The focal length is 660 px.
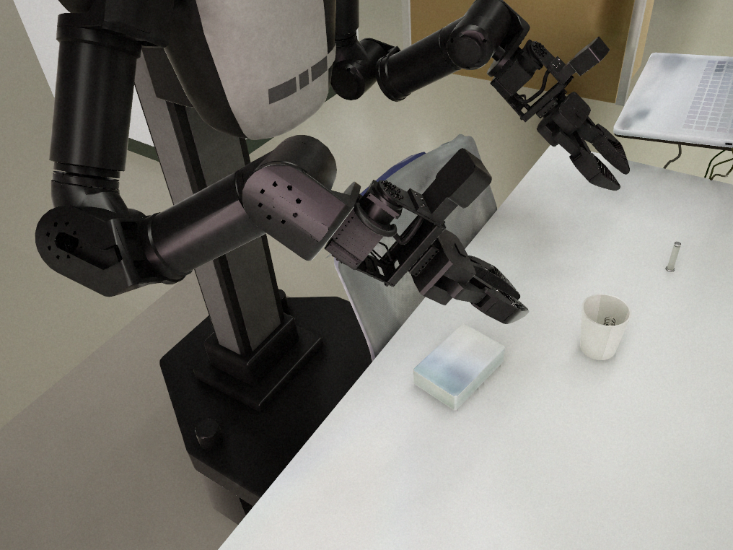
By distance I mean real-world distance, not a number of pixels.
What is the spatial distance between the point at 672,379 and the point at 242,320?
878mm

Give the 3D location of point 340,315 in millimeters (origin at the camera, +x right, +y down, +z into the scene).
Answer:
(-68, 107, 1745)

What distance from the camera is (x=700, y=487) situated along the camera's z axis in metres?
0.82

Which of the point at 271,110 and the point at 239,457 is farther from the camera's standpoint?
the point at 239,457

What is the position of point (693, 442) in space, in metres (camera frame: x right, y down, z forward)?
(0.435, 0.222, 0.872)

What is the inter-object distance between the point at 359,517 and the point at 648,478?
0.37 meters

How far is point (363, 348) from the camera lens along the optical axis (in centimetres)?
165.0

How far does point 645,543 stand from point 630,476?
0.292ft

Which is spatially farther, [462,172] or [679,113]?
[679,113]

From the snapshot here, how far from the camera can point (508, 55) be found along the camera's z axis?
1057 mm

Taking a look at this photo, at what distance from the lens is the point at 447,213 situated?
706 mm

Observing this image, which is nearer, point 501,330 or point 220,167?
point 501,330

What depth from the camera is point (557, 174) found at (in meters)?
1.37

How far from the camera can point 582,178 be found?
1349mm

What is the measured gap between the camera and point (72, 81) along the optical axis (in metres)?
0.74

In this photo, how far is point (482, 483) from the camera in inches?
33.43

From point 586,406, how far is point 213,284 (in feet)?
2.63

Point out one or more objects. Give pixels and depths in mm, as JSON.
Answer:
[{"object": "small white cup", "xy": [604, 345], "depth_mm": 959}, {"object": "laptop", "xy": [692, 88], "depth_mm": 1297}]
